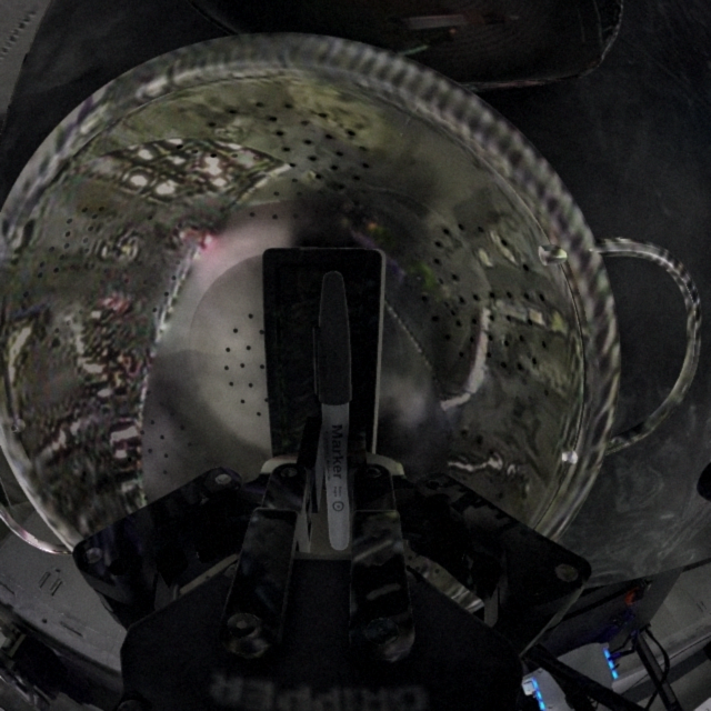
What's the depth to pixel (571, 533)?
~26.0 centimeters.
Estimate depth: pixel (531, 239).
~9.0 centimeters.
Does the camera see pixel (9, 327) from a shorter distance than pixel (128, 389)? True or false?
True.
